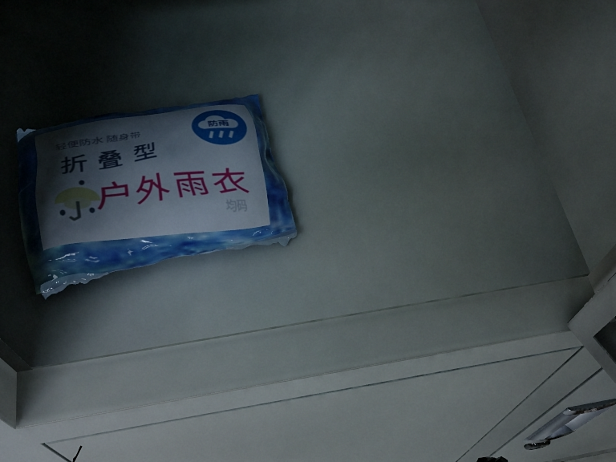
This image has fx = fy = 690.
The distance from the camera to the spot at (432, 165) comes out to 35 centimeters.
Looking through the camera, the spot at (468, 339) is about 31 centimeters away.
The spot at (489, 381) sits 37 centimeters from the camera.
Out of the spot at (42, 396) and the spot at (31, 22), the one further from the camera is the spot at (31, 22).
